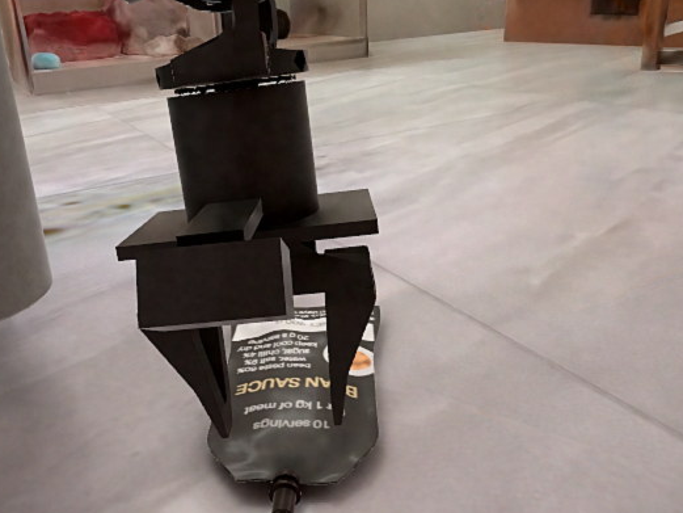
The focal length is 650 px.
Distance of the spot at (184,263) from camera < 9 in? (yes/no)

yes

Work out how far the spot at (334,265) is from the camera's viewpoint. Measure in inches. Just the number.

9.9

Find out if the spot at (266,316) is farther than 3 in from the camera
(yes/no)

yes

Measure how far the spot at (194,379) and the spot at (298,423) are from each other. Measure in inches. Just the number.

4.1

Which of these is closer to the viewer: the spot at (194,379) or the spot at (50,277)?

spot at (194,379)

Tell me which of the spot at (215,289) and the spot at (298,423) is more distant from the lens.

spot at (298,423)

